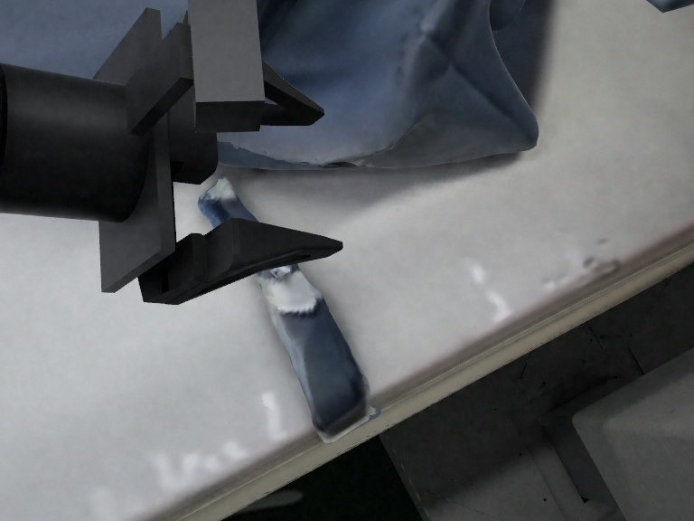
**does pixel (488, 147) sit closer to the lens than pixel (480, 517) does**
yep

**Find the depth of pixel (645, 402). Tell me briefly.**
30.4 inches from the camera.

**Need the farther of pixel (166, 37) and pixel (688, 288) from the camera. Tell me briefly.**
Pixel (688, 288).

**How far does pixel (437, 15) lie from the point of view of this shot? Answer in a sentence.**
It's about 22.8 inches away.

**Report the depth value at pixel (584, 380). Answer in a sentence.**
The depth is 46.0 inches.

